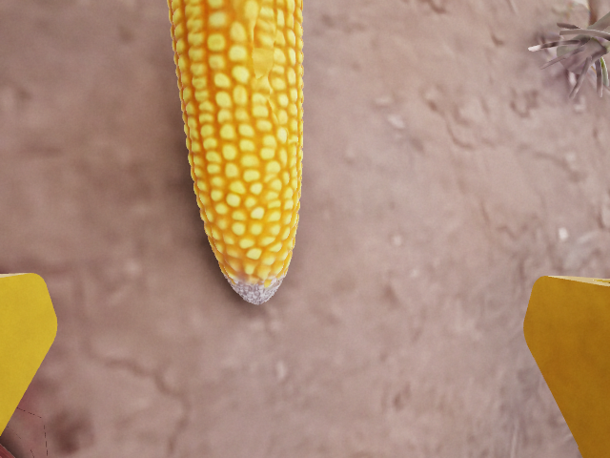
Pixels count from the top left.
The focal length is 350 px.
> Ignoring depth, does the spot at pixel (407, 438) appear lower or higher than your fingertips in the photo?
lower
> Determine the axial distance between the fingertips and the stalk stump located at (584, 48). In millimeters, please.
259 millimeters
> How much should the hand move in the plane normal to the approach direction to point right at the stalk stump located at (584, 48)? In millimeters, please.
right by 234 millimeters, up by 82 millimeters
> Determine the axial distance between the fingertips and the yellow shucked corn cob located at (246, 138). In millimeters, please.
71 millimeters
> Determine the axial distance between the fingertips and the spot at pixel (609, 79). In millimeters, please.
279 millimeters
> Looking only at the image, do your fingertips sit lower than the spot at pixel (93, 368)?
no
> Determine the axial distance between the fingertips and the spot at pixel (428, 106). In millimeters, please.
193 millimeters
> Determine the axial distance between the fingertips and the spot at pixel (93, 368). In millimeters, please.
54 millimeters
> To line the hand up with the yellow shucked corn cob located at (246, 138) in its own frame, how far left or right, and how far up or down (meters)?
left by 0.018 meters, up by 0.028 meters
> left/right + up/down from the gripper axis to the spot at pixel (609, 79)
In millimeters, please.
right by 277 millimeters, up by 60 millimeters
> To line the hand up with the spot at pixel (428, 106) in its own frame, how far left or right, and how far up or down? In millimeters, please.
right by 88 millimeters, up by 38 millimeters
